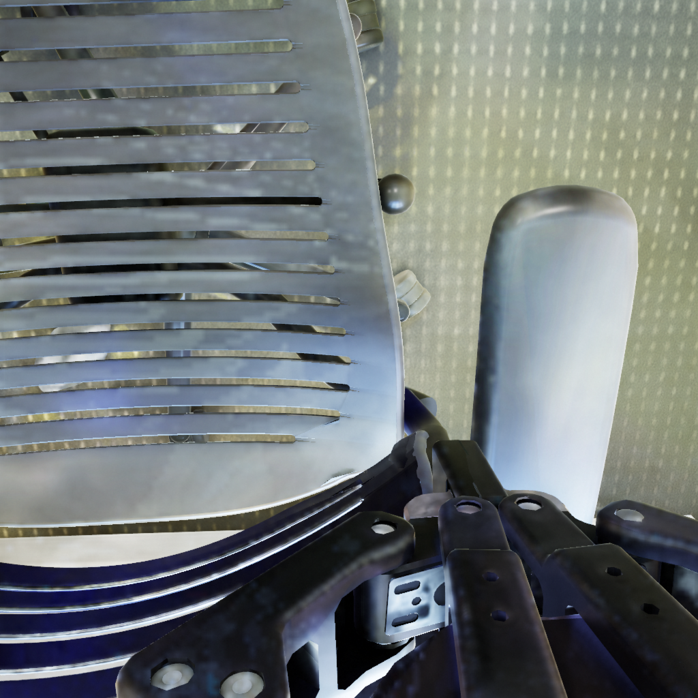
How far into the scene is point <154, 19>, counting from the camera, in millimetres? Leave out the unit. 417
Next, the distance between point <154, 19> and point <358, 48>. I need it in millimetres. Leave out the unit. 450
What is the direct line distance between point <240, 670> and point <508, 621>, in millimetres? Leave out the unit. 36
